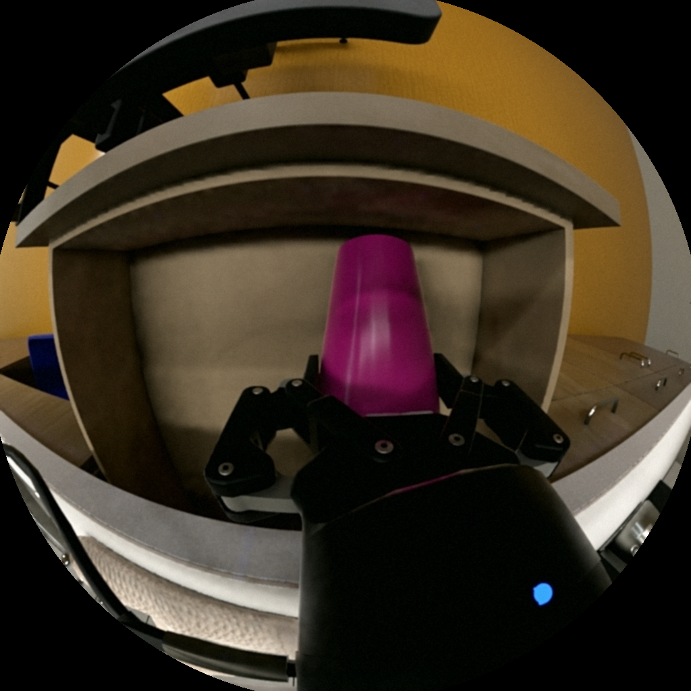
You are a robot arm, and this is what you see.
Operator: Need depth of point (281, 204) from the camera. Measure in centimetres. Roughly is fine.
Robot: 13
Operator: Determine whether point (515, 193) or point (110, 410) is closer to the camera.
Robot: point (515, 193)
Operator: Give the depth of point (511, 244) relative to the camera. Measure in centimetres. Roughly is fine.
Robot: 16
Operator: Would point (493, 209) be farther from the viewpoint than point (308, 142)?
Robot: Yes.
